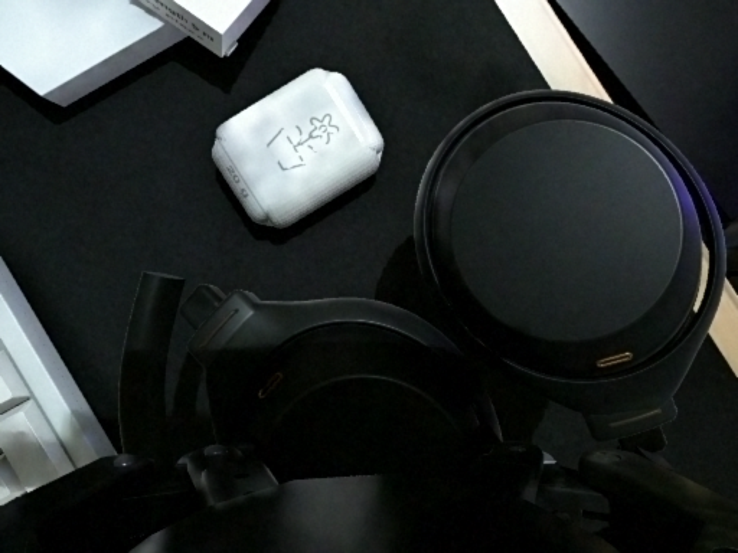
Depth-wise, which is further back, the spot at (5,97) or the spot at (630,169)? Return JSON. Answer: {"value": "spot at (5,97)"}
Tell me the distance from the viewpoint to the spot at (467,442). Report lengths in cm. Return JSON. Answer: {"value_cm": 14.7}
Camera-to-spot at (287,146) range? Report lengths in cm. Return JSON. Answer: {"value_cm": 22.9}
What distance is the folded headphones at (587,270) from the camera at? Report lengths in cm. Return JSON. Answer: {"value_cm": 13.9}
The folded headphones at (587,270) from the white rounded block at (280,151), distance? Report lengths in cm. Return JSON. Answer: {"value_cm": 13.6}
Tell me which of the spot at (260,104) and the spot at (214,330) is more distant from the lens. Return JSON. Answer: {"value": "spot at (260,104)"}
